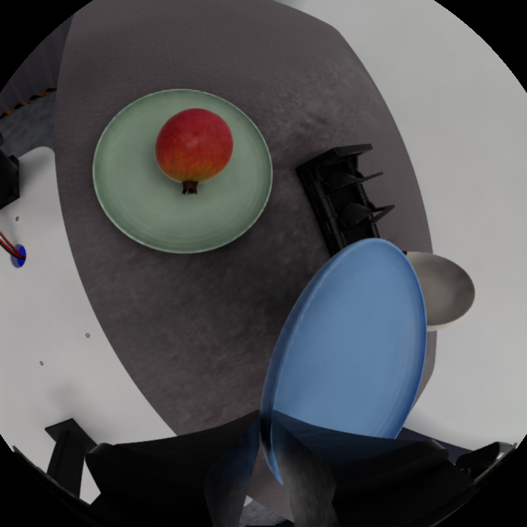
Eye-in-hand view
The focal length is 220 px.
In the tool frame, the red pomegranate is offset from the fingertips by 5.7 centimeters left, 17.7 centimeters up and 3.6 centimeters forward.
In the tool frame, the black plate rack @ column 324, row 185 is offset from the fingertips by 8.5 centimeters right, 21.5 centimeters up and 16.4 centimeters forward.
